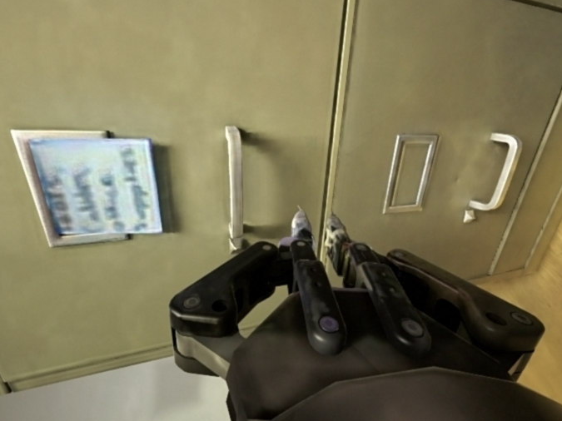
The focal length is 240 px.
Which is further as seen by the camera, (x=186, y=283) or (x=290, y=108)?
(x=186, y=283)

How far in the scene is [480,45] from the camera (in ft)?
0.79

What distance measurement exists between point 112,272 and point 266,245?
170 mm

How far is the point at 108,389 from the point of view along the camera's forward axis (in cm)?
55.7

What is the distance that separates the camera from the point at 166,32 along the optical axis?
0.529 ft

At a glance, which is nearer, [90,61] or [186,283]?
[90,61]

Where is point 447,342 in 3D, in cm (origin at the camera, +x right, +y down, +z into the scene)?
(5.3, 4.2, 7.8)

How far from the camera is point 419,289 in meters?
0.12

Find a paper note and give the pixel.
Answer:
(88,185)

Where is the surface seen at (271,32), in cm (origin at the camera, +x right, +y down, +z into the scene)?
(-0.7, -13.6, 18.0)

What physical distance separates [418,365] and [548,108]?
1.370ft

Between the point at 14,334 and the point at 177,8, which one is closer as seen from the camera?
the point at 177,8

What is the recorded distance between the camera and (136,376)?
1.902ft

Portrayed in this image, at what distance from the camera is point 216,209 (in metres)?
0.22

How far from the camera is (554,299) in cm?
42.1

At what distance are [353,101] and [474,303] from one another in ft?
0.62

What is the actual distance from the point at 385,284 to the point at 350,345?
30 mm

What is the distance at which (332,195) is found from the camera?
0.25 m
